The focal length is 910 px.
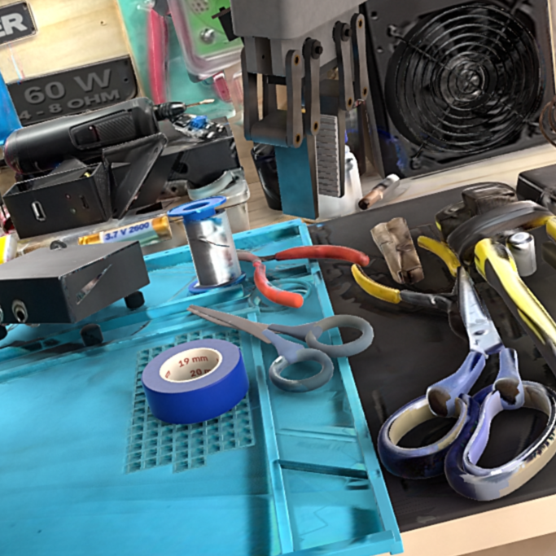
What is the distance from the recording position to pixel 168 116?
0.713m

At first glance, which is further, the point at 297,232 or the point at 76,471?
the point at 297,232

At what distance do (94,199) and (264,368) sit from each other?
0.837ft

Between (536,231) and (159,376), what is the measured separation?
0.269m

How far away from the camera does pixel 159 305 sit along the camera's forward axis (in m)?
0.584

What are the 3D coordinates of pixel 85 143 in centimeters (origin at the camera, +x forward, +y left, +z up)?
(71.3, 15.2, 10.6)

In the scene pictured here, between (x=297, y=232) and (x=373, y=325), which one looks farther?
(x=297, y=232)

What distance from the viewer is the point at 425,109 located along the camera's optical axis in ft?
2.405

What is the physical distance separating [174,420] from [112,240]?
0.789 ft

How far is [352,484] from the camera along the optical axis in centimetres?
39.4

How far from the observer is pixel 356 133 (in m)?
0.748

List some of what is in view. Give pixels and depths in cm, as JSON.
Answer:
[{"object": "red handled side cutters", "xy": [258, 274], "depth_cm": 58.2}, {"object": "large blue scissors", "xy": [424, 407], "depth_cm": 42.5}, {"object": "small scissors", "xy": [286, 351], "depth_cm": 48.8}]

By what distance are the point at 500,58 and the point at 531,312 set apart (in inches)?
12.36

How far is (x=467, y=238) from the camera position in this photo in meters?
0.541

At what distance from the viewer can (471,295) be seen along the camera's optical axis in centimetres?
49.8

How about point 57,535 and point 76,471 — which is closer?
point 57,535

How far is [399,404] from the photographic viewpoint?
0.449 metres

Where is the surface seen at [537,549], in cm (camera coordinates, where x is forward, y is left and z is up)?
(45.9, -12.8, -13.4)
